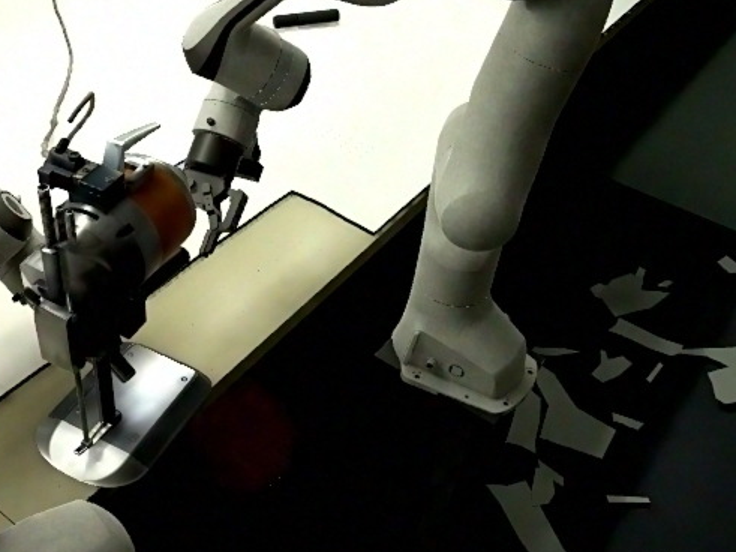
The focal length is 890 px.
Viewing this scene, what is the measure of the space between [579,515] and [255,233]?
1136 millimetres

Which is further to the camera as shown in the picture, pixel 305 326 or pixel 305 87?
pixel 305 326

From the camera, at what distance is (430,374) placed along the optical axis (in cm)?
135.9

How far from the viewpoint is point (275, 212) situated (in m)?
1.637

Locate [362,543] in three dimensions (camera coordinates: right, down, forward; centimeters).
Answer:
(-1.5, 50.6, 171.5)

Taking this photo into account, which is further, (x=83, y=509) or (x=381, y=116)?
(x=381, y=116)

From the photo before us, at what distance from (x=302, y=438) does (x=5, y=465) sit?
3.211 ft

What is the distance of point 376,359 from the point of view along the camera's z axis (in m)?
1.381

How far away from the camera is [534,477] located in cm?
224.7

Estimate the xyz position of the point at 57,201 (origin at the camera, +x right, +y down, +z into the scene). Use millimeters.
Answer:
(-565, -135, 1573)

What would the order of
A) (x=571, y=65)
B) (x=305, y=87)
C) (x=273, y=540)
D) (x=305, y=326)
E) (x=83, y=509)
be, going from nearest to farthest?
(x=83, y=509) → (x=571, y=65) → (x=305, y=87) → (x=273, y=540) → (x=305, y=326)

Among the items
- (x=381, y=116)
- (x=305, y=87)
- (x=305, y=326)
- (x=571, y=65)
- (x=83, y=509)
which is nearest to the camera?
(x=83, y=509)

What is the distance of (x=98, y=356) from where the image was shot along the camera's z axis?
105.9cm

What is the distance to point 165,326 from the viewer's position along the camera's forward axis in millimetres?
1391

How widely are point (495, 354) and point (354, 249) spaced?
14.77 inches

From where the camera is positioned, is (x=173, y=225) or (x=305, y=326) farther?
(x=305, y=326)

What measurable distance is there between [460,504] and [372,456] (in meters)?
0.713

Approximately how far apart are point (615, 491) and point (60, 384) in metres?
1.490

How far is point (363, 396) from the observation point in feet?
7.977

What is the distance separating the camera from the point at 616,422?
8.041 feet

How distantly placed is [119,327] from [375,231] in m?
0.649

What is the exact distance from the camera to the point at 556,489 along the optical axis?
7.395 feet

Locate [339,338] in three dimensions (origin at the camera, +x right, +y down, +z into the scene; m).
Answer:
(-0.076, 0.159, 2.305)
